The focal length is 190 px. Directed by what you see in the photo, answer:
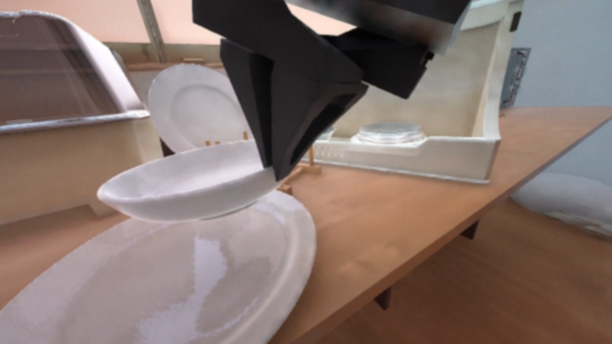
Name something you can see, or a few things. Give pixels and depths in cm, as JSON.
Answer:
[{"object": "pale saucer", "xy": [399, 127], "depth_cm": 52.1}, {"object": "white dish", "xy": [177, 185], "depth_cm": 17.9}]

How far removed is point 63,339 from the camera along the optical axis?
0.426 feet

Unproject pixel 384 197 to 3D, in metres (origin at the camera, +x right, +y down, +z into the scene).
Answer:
(0.120, 0.039, 0.289)

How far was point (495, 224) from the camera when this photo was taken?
53.40 inches

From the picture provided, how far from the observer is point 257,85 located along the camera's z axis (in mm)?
78

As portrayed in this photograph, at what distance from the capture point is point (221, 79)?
475mm

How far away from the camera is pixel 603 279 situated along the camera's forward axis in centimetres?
94.0

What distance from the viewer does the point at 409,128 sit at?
491 mm

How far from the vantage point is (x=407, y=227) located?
8.79 inches

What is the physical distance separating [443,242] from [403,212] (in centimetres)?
5.2

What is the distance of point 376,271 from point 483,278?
4.183 ft

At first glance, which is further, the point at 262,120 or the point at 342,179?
the point at 342,179

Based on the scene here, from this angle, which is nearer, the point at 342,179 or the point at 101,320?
the point at 101,320

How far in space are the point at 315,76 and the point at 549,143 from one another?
2.230ft

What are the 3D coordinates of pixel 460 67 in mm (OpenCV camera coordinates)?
(368, -250, 458)

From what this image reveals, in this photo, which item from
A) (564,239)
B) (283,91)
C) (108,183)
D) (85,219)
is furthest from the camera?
(564,239)

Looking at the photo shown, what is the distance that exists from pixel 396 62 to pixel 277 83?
56 millimetres

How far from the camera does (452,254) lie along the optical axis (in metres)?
1.149
